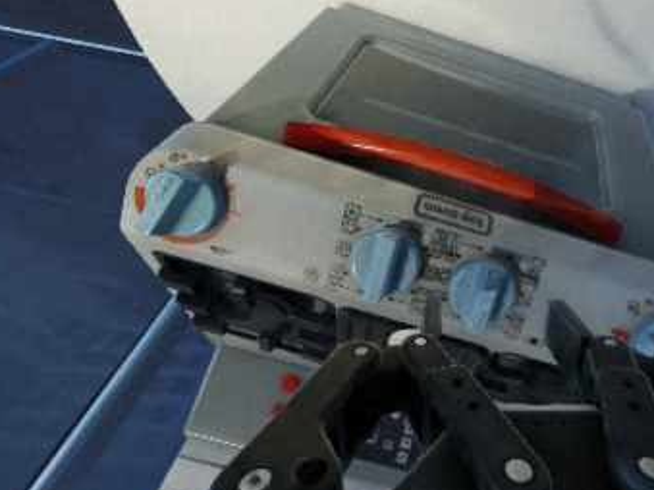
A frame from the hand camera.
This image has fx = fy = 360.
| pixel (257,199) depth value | 235 millimeters. |
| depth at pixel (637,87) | 350 millimeters. |
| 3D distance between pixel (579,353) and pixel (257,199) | 189 millimeters. |
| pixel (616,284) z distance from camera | 178 millimeters. |
